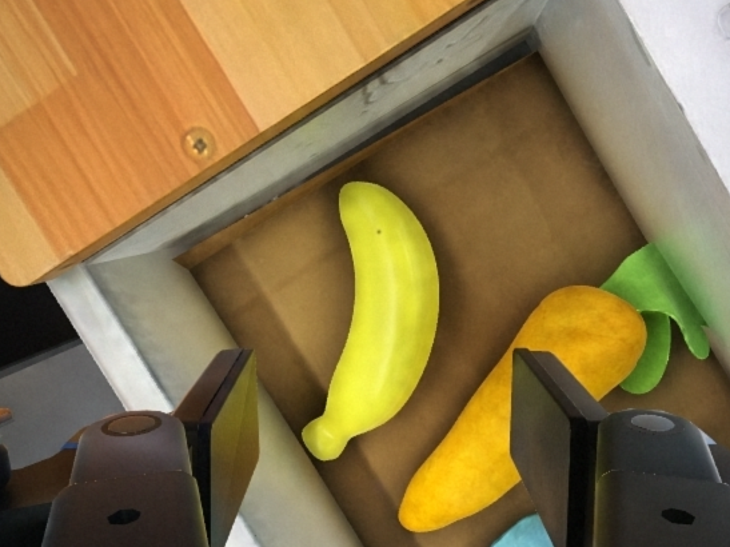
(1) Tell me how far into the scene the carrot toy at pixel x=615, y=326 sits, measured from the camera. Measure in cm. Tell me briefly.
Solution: Along the camera's viewing axis, the carrot toy at pixel x=615, y=326 is 21.5 centimeters out.
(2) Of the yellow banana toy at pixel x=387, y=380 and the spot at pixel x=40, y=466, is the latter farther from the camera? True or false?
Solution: false
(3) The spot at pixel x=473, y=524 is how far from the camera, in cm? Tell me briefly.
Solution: The estimated depth of the spot at pixel x=473, y=524 from the camera is 25.4 centimeters.
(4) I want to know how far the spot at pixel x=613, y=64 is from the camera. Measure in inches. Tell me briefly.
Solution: In this image, the depth of the spot at pixel x=613, y=64 is roughly 7.3 inches.
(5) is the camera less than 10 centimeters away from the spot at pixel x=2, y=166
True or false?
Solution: false
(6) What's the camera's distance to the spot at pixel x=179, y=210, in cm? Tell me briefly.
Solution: The z-distance from the camera to the spot at pixel x=179, y=210 is 18.7 centimeters.
